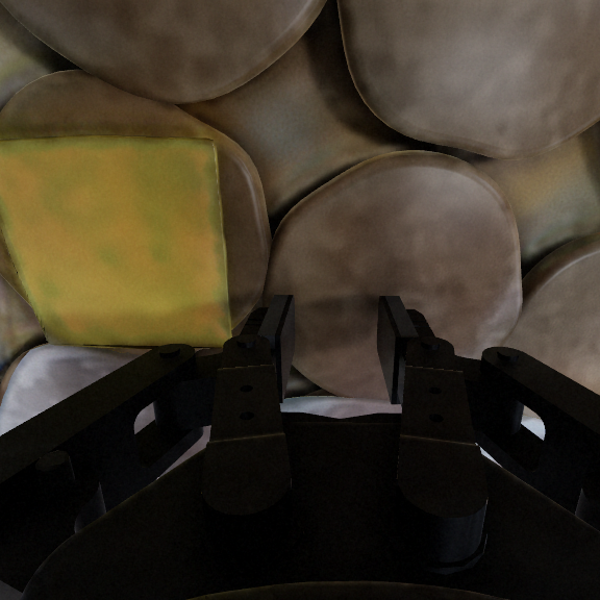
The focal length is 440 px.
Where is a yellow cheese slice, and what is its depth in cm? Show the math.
Location: (83, 216)
Edges: (7, 249), (224, 236)
Span in the image = √((224 - 7)² + (249 - 236)²) = 217 px
Actual span ≈ 7.4 cm
Distance = focal length · actual span / span in the image = 440 · 7.4 / 217 = 15.0 cm
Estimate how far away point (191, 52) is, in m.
0.125
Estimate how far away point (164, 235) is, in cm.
14.8
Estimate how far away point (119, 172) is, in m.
0.138
